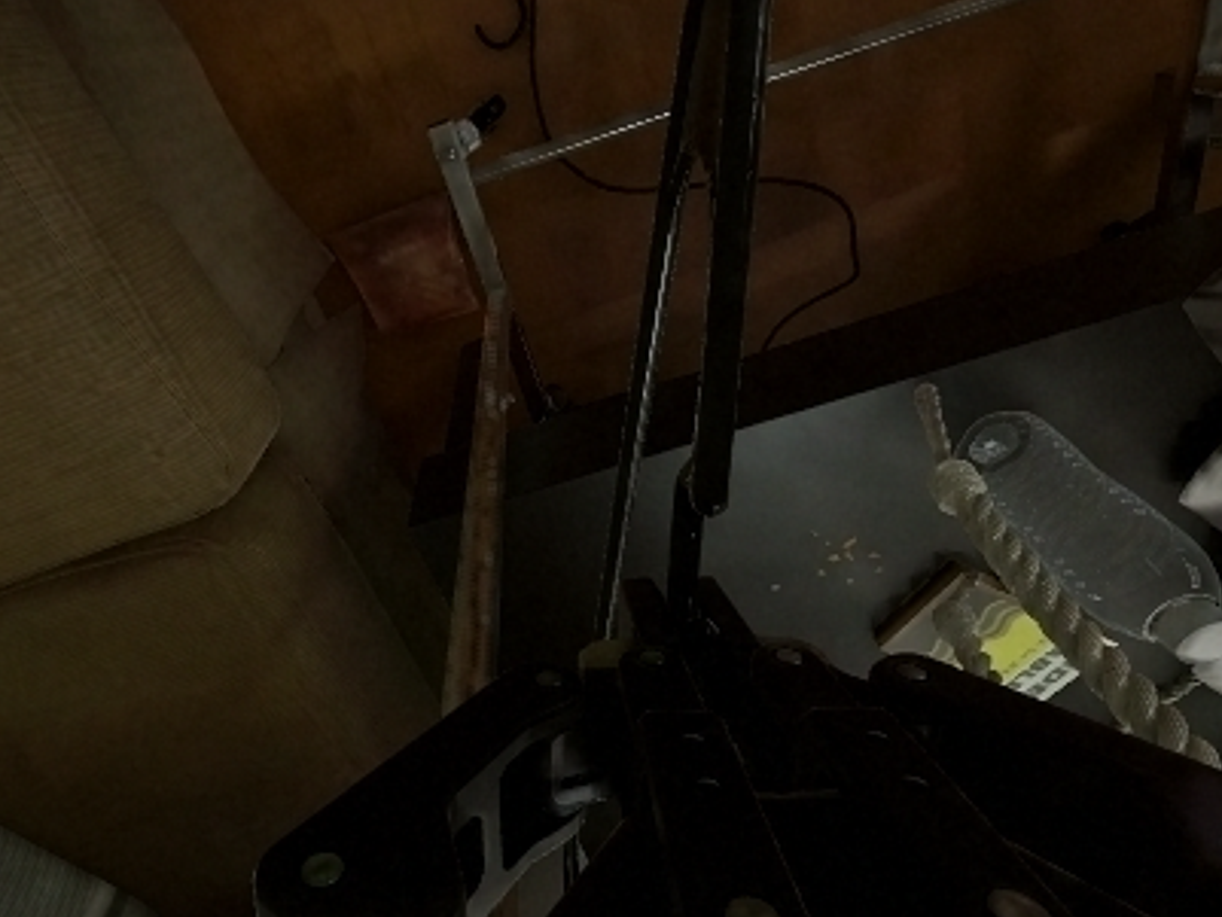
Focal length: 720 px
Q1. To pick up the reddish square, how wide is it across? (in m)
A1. 0.128 m

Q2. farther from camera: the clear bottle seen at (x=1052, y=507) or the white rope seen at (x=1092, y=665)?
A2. The clear bottle

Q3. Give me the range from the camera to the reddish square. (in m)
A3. 0.841 m

